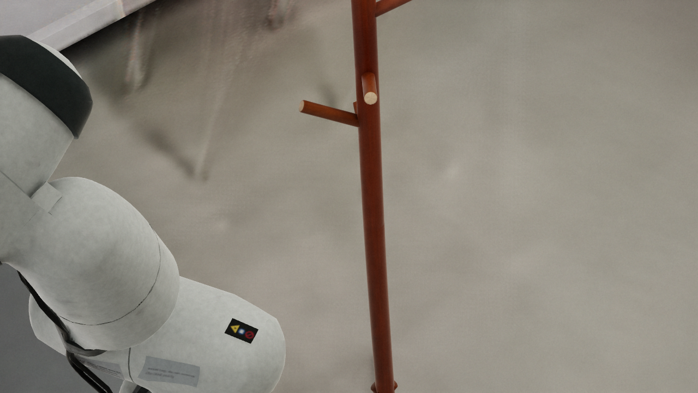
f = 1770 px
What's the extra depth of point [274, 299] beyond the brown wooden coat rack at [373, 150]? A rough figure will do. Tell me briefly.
0.9 m.

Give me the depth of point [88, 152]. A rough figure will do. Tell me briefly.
Approximately 3.7 m.

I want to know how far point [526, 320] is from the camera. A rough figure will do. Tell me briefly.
Approximately 3.4 m.

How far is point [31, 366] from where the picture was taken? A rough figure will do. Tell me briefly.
Its depth is about 2.5 m.

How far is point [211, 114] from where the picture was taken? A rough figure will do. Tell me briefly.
Point [211, 114] sits about 3.8 m away.

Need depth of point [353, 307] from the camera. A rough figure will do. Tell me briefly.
It's about 3.5 m away.

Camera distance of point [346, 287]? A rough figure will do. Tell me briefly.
3.5 m from the camera.

